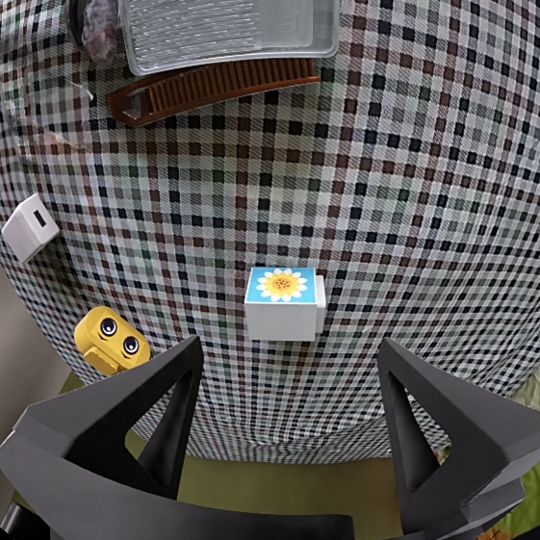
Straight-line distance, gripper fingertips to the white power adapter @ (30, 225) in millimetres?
About 189 mm
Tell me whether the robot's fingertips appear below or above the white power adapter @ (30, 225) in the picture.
Below
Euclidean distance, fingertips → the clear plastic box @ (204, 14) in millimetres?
About 134 mm
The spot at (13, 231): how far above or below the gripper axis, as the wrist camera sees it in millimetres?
38 mm up
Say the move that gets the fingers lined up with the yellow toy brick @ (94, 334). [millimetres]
151 mm to the left, 48 mm down
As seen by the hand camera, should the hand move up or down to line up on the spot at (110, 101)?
Up
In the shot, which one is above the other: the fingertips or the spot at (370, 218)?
The spot at (370, 218)
